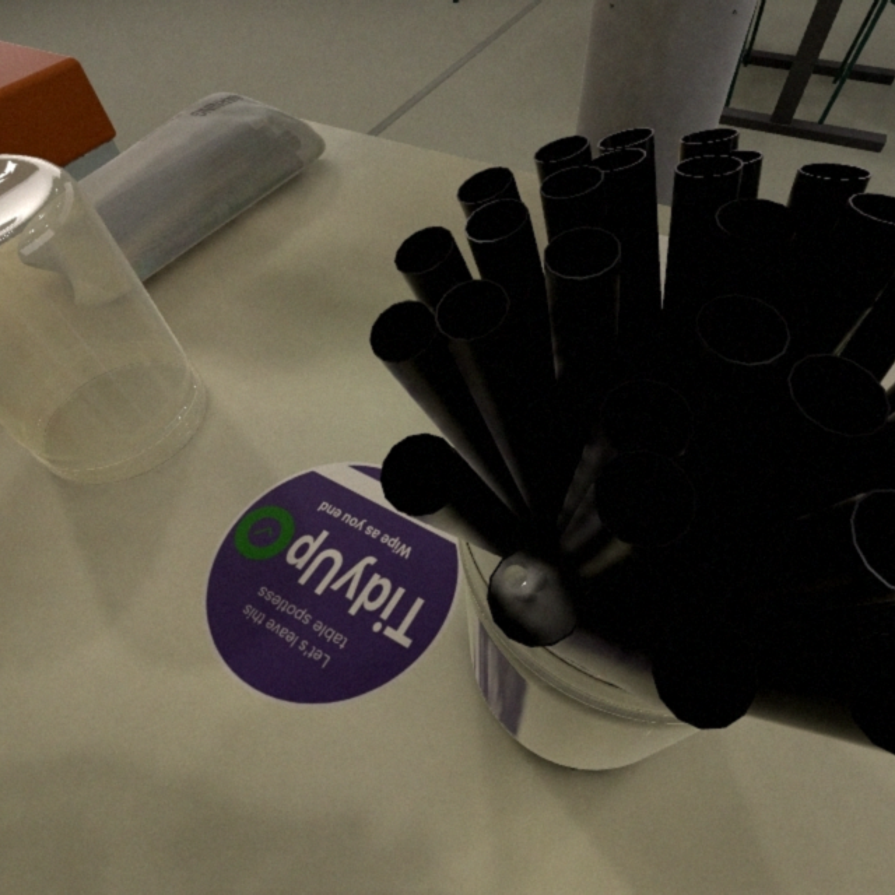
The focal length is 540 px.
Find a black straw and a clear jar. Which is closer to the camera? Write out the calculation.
Black straw: at (811, 676), depth ≈ 5.8 cm
Clear jar: at (97, 341), depth ≈ 24.2 cm
Depths: 5.8 < 24.2
Answer: black straw
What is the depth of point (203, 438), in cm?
31.4
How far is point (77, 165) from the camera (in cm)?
129.7
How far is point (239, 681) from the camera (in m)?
0.24
